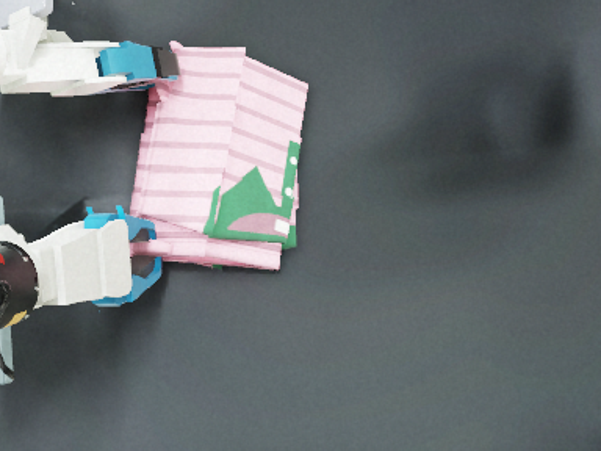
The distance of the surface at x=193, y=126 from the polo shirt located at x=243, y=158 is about six centimetres.
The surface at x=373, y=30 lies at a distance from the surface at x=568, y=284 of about thirty-six centimetres.
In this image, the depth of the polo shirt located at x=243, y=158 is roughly sixty-seven centimetres.
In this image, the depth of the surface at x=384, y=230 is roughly seventy centimetres.
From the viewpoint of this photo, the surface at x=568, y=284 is sixty-nine centimetres away.
